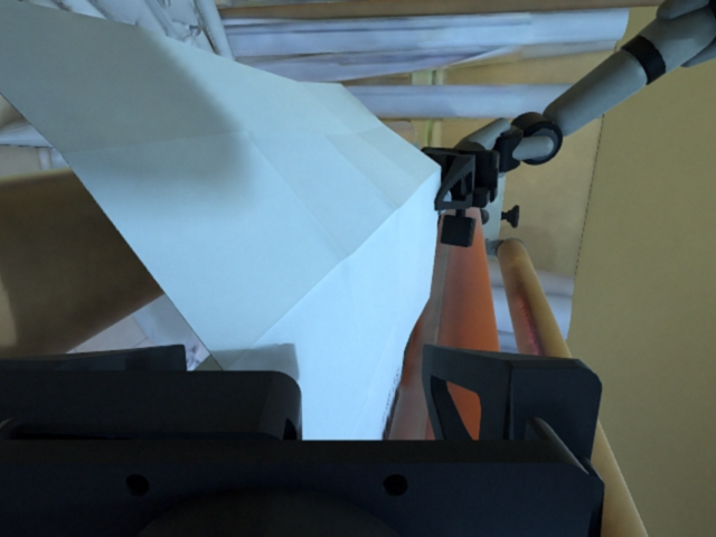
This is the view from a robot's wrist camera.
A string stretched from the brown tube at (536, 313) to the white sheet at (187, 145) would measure 90.6 centimetres.
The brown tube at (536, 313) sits 98.1 centimetres from the camera.
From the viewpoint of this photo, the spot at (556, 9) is 137.9 centimetres away.
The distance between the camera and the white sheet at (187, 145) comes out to 19.7 centimetres.
